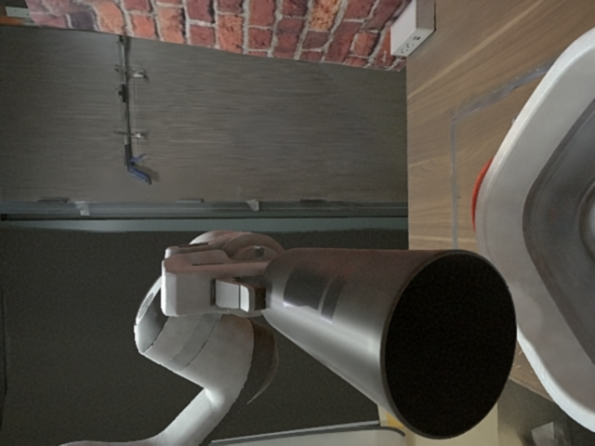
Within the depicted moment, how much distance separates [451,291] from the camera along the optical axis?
0.826ft

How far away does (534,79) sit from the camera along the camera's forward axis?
61.5cm

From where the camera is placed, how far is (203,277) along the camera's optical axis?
0.342m

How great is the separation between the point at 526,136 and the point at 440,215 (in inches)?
21.65

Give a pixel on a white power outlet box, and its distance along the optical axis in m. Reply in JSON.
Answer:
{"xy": [403, 36], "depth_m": 0.948}

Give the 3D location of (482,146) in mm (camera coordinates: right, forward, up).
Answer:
(324, 740, 134)

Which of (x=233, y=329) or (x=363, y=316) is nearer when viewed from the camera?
(x=363, y=316)

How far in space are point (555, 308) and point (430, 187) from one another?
59.1 centimetres

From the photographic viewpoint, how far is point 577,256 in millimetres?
389

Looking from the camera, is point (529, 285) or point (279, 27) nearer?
point (529, 285)

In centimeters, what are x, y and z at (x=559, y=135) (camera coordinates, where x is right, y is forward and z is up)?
(21.9, 35.4, 7.3)

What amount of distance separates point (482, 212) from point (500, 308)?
7.71 inches

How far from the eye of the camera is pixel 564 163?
0.371m

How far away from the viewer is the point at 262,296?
315mm

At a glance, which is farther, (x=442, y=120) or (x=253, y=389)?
(x=442, y=120)

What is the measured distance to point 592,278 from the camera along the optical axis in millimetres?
375

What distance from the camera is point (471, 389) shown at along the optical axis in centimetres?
22.7

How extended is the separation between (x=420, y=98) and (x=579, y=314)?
0.720 metres

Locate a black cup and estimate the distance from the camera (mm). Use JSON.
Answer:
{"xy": [444, 381], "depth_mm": 241}
